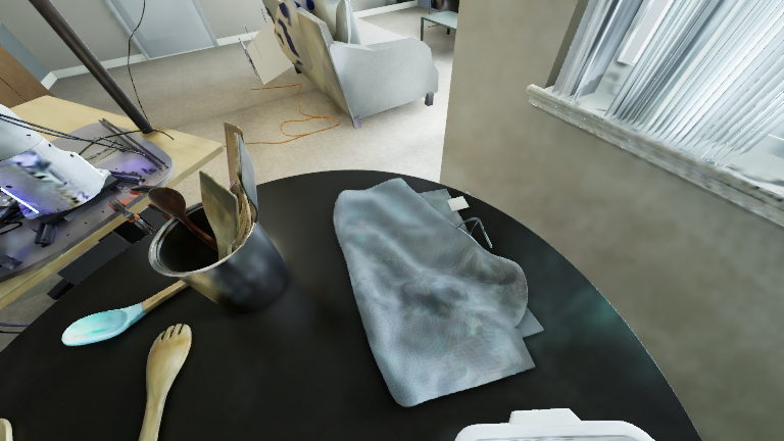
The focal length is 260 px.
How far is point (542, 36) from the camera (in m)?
0.631
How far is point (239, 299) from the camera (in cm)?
41.3
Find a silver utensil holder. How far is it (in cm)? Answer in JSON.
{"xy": [239, 271], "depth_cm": 37.4}
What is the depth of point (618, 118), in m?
0.566
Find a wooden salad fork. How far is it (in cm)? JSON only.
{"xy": [162, 375], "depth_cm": 39.0}
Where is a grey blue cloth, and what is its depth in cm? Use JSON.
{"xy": [423, 326], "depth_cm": 41.5}
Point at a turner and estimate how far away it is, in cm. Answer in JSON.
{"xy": [246, 179], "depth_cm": 29.5}
